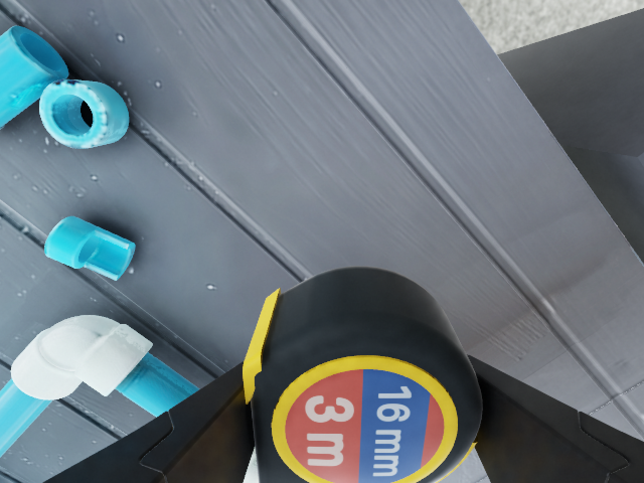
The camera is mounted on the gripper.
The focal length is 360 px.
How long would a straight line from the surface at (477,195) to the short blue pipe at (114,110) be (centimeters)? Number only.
16.4
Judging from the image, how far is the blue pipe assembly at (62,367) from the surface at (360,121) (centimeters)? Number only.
17.6
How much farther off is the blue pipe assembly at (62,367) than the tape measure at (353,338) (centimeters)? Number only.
9.6
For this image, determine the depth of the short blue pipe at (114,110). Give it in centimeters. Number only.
15.2
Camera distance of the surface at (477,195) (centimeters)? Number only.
17.3
